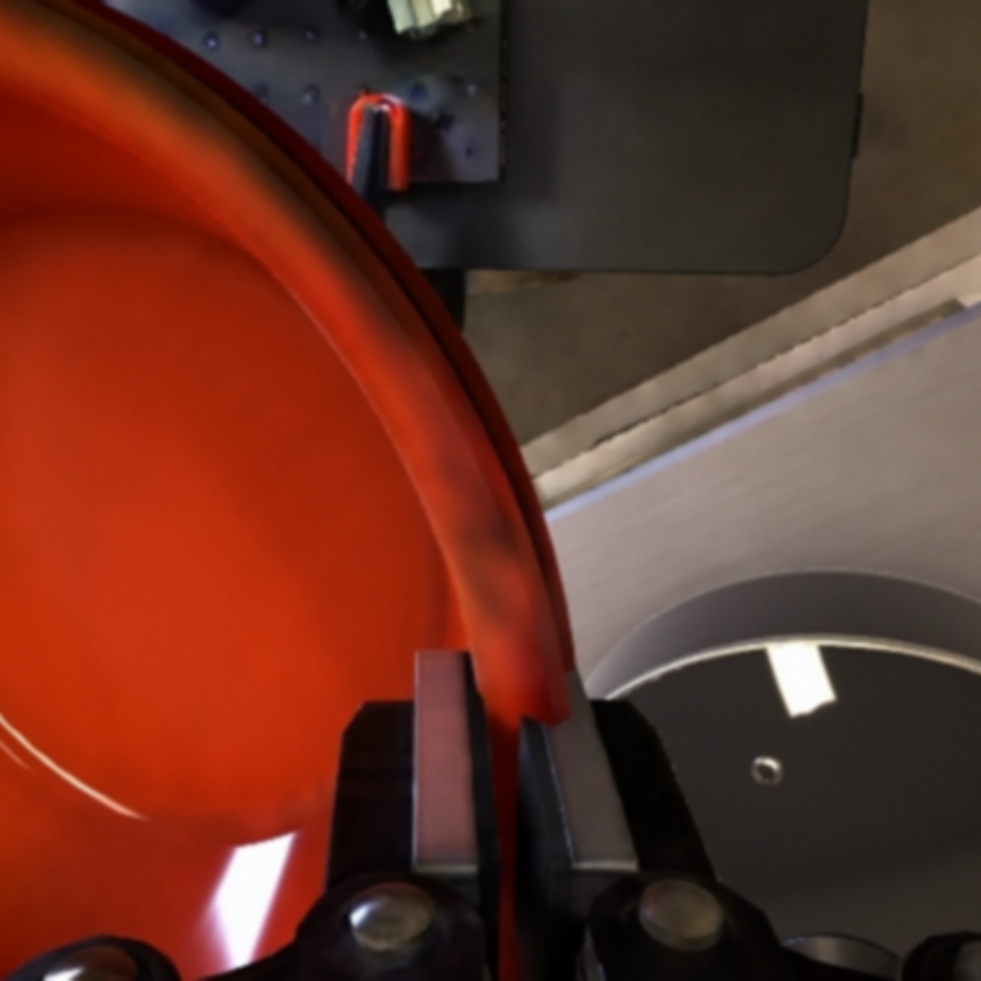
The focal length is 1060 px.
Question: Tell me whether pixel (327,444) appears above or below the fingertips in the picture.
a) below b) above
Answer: b

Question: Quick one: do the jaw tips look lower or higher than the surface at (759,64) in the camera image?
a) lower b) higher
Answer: a

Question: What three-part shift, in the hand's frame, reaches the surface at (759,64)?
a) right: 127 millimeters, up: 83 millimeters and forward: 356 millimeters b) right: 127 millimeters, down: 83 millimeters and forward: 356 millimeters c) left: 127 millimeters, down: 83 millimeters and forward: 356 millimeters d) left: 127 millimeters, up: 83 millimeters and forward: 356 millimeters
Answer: a

